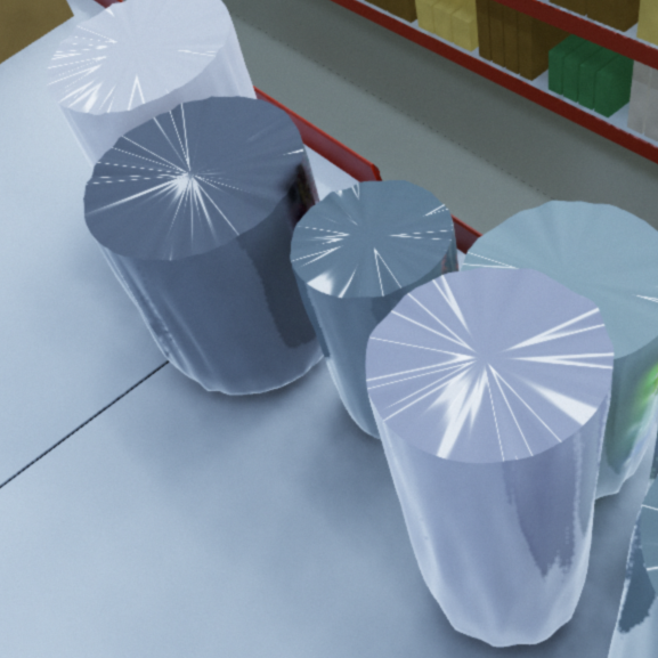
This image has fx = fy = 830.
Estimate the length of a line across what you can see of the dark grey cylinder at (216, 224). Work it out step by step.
True size ≈ 20.6 cm
Edges: (159, 115), (297, 377)
Size in pixels = sqrt((297 - 159)^2 + (377 - 115)^2) = 296 px
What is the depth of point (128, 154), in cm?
56.2
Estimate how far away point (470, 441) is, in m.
0.298
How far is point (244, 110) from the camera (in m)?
0.556
